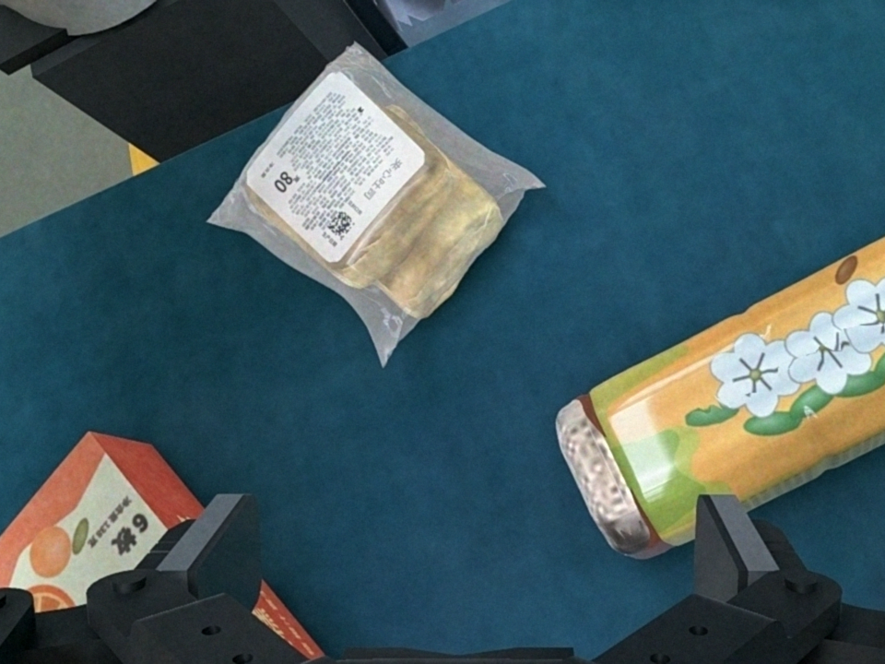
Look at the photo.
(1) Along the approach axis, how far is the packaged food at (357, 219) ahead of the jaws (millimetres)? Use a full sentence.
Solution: Moving straight along its axis, the tool tip reaches the level of the packaged food at (357, 219) after 233mm.
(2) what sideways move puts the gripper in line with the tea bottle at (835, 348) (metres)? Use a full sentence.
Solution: The TCP must translate sideways to align with the tea bottle at (835, 348), by 0.115m right.
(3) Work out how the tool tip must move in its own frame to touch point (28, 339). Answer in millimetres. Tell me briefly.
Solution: The gripper should go 247mm left, 29mm down and 319mm forward.
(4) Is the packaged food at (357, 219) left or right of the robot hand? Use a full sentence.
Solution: Aligning the TCP with the packaged food at (357, 219) requires a shift to the left.
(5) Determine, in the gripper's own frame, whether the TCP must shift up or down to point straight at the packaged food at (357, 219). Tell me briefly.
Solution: Go up.
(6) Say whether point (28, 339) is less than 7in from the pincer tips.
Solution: No
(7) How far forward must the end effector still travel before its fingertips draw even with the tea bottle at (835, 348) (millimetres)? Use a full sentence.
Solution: Projected onto the approach axis, the distance from the fingertips to the tea bottle at (835, 348) comes to 140mm.
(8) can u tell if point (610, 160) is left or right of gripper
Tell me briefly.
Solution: In this image, point (610, 160) sits on the gripper's right.
